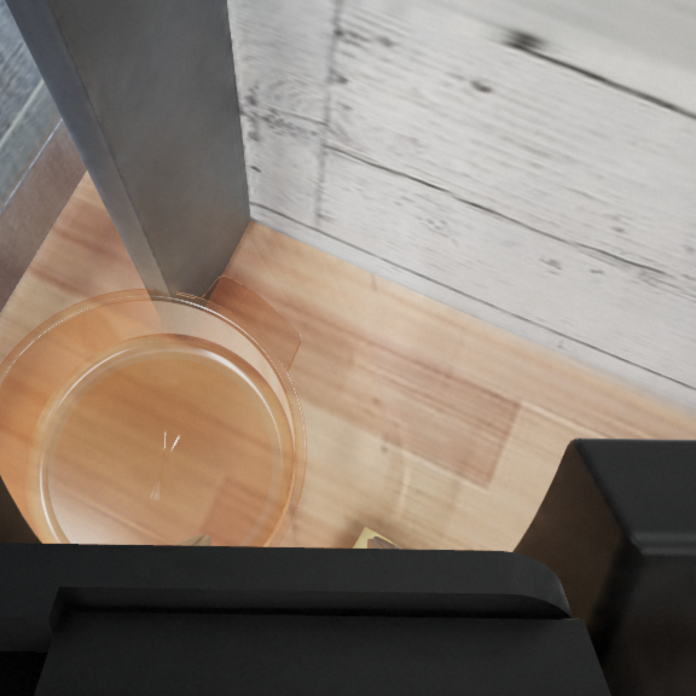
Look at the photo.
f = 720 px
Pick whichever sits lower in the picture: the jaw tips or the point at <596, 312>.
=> The jaw tips.
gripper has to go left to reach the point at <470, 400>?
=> No.
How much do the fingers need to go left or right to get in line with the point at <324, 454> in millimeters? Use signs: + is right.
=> 9
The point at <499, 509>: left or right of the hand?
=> right
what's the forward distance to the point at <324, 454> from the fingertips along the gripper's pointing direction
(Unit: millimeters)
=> 58
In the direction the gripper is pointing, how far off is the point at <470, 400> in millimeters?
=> 72
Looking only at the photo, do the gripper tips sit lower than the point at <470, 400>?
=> Yes.
